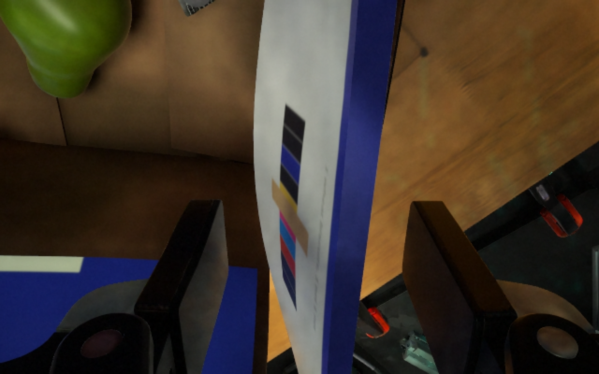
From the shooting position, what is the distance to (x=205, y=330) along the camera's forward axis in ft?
0.262

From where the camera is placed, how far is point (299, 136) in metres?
0.093

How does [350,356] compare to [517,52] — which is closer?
[350,356]

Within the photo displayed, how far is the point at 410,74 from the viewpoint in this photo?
0.948 ft

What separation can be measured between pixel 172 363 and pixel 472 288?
1.93 inches

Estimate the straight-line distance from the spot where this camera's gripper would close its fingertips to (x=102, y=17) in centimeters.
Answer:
18.5

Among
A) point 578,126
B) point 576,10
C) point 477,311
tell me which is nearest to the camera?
point 477,311

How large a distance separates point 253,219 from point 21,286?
0.121 metres

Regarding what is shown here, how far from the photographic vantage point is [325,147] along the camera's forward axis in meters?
0.080

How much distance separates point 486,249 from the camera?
0.452 meters

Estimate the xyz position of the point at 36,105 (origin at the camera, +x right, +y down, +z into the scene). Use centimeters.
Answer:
(-18.0, -5.6, 29.0)

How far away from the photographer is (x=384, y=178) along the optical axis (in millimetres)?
328

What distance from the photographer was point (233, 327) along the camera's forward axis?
0.478ft

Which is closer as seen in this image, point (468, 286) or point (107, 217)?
point (468, 286)

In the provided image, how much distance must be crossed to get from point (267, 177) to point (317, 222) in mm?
38

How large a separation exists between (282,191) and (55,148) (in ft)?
0.844

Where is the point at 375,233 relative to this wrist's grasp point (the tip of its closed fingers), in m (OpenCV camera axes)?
(0.060, 0.028, 0.251)

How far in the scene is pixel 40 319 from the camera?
0.484 ft

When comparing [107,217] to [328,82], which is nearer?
[328,82]

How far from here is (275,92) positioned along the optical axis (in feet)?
0.350

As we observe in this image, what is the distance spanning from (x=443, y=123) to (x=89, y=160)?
0.251 metres

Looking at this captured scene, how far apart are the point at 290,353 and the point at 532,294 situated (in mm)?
522

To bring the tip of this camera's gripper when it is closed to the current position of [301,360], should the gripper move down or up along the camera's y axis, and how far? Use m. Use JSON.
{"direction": "down", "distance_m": 0.039}

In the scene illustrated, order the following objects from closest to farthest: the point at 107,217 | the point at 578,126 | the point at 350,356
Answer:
the point at 350,356 < the point at 107,217 < the point at 578,126

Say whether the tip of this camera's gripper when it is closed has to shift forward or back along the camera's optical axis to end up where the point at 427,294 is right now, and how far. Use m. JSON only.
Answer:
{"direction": "back", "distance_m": 0.017}

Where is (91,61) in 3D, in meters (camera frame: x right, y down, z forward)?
(-0.117, -0.070, 0.237)

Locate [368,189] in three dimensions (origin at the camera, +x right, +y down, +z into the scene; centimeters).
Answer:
(1.2, 0.0, 7.2)
